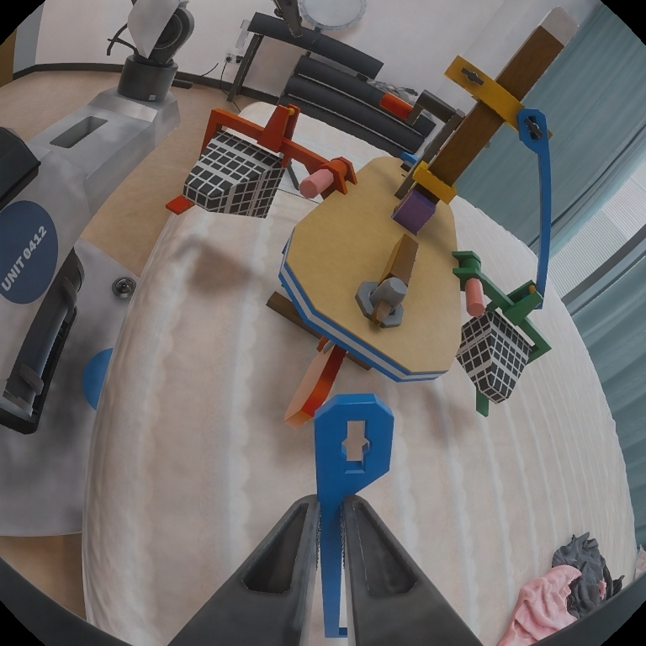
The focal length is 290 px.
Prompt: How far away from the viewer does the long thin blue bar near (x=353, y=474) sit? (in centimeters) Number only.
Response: 7.6

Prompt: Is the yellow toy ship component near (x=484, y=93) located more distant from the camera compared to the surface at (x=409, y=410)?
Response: nope

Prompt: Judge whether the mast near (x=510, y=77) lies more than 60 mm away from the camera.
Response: yep

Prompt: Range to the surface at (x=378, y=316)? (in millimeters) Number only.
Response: 125

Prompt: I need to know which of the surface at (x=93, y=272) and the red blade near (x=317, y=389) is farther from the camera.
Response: surface at (x=93, y=272)

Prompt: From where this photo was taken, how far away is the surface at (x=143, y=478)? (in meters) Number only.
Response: 0.157

